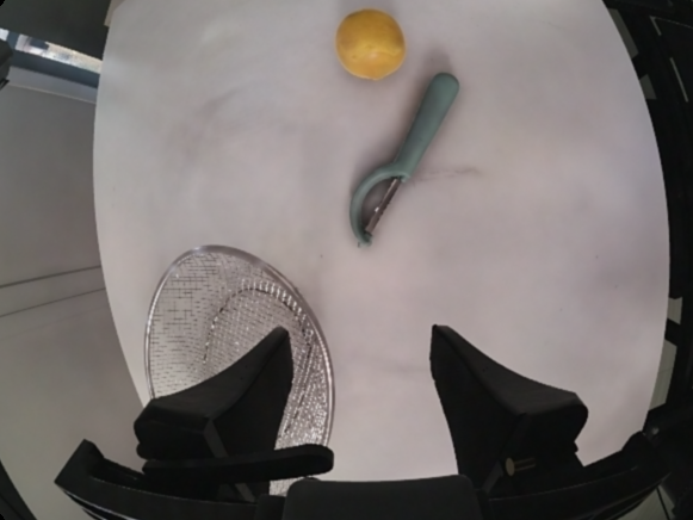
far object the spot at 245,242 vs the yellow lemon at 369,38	The spot at 245,242.
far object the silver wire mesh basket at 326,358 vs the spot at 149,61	The spot at 149,61.
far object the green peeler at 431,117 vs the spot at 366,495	The green peeler at 431,117.
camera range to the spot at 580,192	200 mm.
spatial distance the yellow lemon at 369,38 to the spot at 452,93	78 mm.
